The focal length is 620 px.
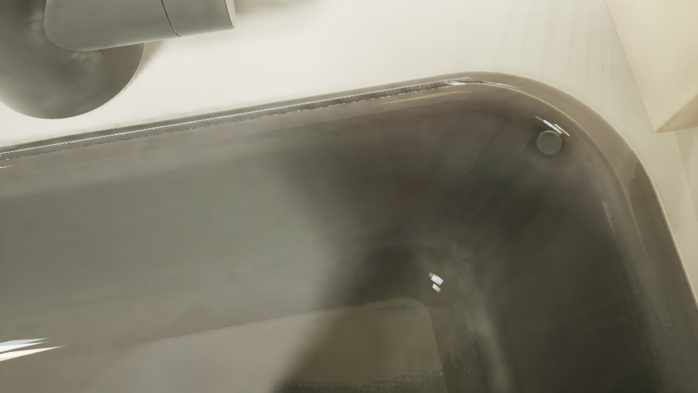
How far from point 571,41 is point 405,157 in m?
0.047

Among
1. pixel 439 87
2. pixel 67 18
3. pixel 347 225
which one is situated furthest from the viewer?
pixel 347 225

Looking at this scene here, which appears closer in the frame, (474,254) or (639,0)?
(639,0)

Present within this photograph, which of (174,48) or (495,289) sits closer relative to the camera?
(174,48)

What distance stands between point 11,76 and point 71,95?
13 millimetres

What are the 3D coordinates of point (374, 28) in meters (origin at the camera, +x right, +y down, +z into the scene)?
(0.006, -0.039, 0.144)

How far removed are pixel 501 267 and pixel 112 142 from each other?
0.101 m

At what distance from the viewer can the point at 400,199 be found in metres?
0.162

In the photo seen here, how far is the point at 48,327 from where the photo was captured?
0.177 meters

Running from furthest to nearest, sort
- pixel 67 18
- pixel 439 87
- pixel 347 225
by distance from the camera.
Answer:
pixel 347 225 → pixel 439 87 → pixel 67 18

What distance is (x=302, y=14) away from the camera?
0.145 meters

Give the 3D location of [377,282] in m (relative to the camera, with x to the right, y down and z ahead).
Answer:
(0.008, 0.025, 0.184)

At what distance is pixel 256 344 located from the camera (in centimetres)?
17.9

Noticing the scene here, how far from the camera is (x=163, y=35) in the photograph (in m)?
0.119

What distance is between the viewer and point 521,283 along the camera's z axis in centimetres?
15.7

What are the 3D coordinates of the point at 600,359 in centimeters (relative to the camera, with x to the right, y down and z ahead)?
(5.3, 3.5, 13.1)

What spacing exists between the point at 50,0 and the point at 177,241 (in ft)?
0.232

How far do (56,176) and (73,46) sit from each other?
0.094ft

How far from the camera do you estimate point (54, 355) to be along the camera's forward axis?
178mm

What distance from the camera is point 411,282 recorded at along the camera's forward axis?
0.604ft

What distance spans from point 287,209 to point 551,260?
0.065 meters

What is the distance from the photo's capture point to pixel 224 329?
0.181 metres
